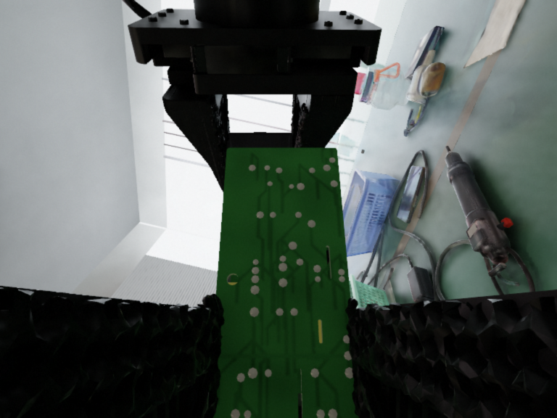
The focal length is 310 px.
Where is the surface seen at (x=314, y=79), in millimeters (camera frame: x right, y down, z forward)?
(15, -55, 133)

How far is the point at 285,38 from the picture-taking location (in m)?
0.12

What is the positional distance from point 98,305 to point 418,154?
88.1 centimetres

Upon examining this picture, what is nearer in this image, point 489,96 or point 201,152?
point 201,152

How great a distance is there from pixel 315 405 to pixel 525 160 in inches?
19.09

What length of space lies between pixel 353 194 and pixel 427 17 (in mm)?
610

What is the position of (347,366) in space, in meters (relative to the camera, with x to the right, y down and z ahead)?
(0.017, 0.038, 0.076)

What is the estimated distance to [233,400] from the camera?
0.240 feet

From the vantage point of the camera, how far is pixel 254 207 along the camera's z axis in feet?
0.30

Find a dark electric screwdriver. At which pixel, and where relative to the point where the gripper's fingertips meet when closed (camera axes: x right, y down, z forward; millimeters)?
(479, 211), offset (283, -31, 355)

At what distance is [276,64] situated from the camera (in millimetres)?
129

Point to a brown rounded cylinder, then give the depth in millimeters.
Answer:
(428, 89), 769 millimeters

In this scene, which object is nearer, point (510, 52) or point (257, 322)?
point (257, 322)

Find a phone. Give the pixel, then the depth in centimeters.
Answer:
(418, 173), 75.1 centimeters

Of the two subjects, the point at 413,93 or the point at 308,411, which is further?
the point at 413,93

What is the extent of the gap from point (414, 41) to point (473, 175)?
781mm

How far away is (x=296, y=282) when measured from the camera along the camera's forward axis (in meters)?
0.08

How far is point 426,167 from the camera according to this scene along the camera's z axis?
2.371 ft

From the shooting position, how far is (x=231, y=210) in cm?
9.2

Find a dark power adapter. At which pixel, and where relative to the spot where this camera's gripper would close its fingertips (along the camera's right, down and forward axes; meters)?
[419, 278], offset (0.268, 0.097, 0.507)

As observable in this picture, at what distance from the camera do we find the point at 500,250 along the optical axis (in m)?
0.39

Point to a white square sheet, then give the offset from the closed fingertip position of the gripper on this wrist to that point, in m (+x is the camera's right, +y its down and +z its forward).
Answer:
(498, 29), offset (0.388, -0.353, 0.464)
